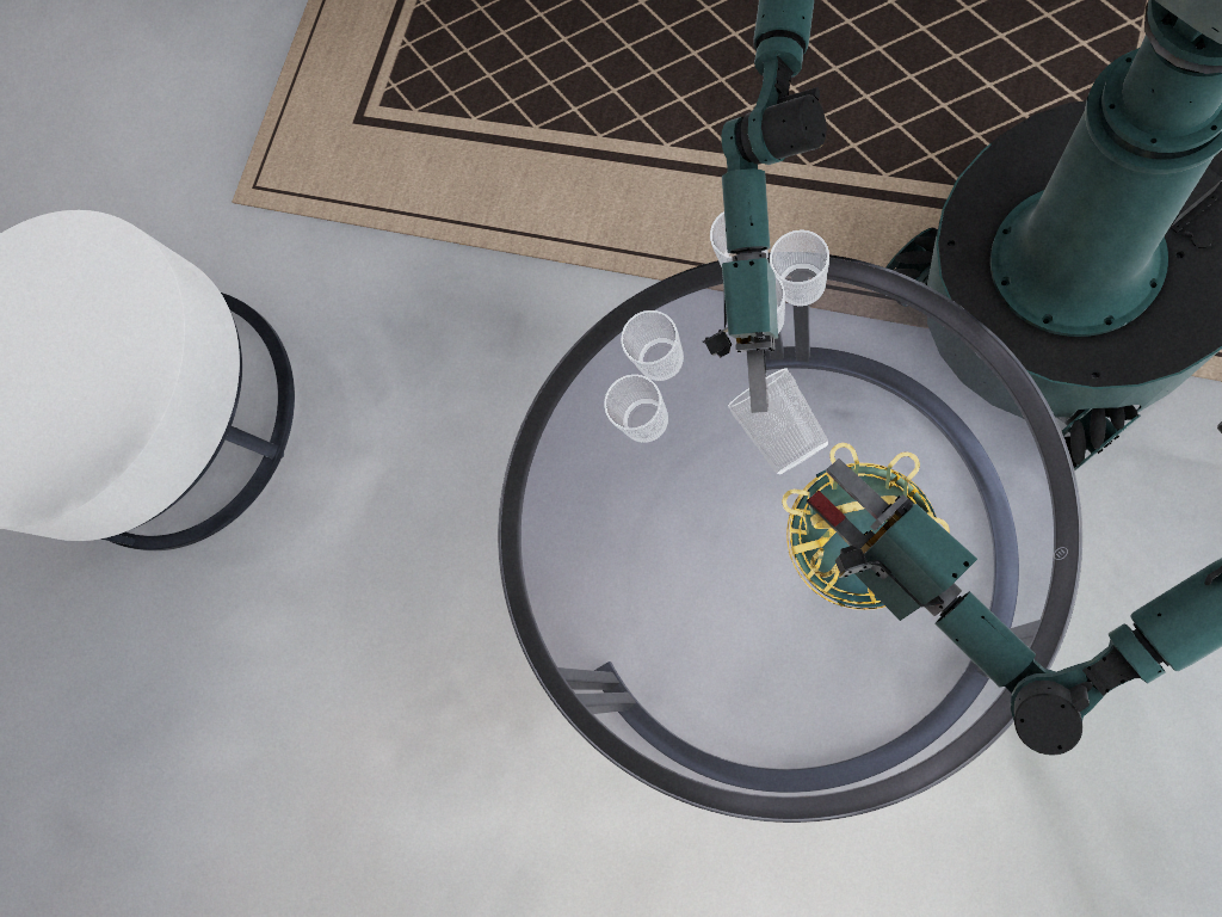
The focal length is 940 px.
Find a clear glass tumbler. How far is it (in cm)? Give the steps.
Pixel: (628, 397)
Opposite edges: (617, 428), (657, 388)
Size in the image = √((657 − 617)² + (428 − 388)²) = 57 px
True size ≈ 8.1 cm
Distance from the camera = focal length × true size / size in the image = 940 × 8.1 / 57 = 133.6 cm
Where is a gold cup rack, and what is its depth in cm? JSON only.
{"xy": [819, 554], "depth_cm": 110.6}
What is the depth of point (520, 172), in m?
2.021
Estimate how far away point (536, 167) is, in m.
2.015
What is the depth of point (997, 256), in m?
1.471
